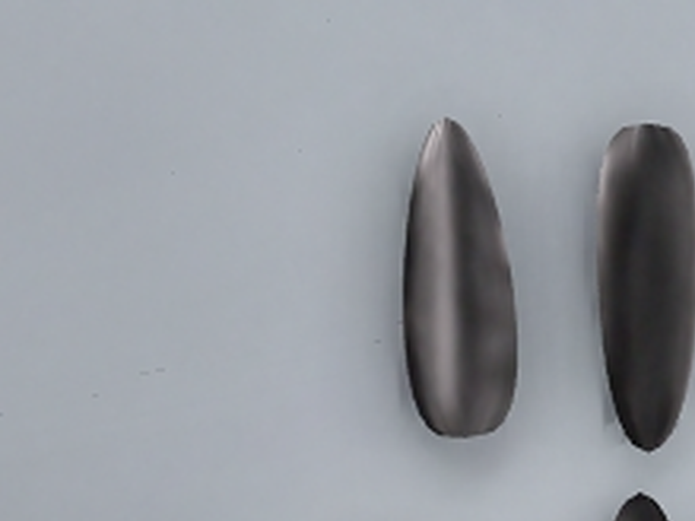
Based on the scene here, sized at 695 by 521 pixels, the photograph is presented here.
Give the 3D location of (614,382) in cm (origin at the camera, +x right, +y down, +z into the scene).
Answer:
(2.4, 1.1, 19.0)

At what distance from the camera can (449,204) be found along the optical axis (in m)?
0.19

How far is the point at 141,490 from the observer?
0.20 metres

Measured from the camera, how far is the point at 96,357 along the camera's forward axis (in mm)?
198

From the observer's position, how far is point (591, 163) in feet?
0.64

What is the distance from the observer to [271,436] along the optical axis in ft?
0.64

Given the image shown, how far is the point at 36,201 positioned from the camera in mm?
198

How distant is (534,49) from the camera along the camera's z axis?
19.4 centimetres

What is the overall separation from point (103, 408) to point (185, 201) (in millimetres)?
20

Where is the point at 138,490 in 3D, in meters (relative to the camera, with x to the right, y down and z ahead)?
(-0.019, 0.021, 0.197)

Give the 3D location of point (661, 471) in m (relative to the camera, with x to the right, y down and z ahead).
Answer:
(0.028, 0.019, 0.193)

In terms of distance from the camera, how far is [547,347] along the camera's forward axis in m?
0.19

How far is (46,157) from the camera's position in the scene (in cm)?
19.8
